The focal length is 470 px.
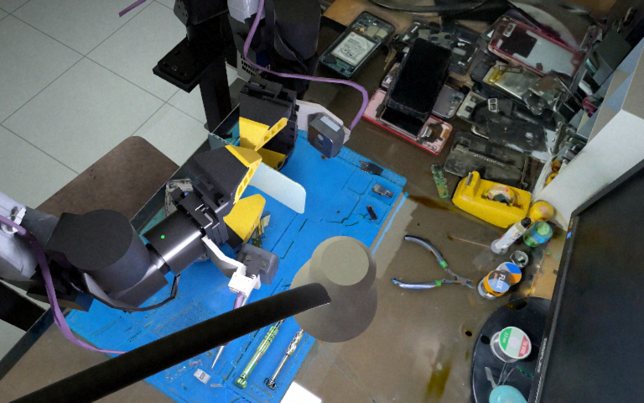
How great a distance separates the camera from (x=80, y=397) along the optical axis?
162mm

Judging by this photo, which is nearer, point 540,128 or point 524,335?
point 524,335

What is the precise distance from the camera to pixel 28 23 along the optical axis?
1.88 m

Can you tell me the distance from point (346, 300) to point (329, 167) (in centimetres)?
54.7

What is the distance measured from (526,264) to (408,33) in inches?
19.35

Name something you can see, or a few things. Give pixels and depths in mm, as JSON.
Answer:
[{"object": "phone case", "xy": [521, 44], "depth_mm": 868}, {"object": "green screwdriver", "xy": [253, 360], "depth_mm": 601}, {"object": "opened phone", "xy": [376, 28], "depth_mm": 904}]

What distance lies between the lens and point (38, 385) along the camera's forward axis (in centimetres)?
58.3

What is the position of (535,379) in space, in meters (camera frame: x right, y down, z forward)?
(0.254, 0.212, 0.556)

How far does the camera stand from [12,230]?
1.295 feet

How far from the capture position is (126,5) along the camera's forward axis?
6.443 feet

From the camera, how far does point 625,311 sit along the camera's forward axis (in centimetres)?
46.0

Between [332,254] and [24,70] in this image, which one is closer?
[332,254]

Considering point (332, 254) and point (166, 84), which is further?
point (166, 84)

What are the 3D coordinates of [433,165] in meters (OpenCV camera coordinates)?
(0.188, -0.060, 0.785)

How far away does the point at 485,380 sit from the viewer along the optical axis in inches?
24.27

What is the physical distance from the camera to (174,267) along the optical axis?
480mm

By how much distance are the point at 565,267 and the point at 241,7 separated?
0.54m

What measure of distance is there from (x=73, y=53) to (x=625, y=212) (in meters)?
1.93
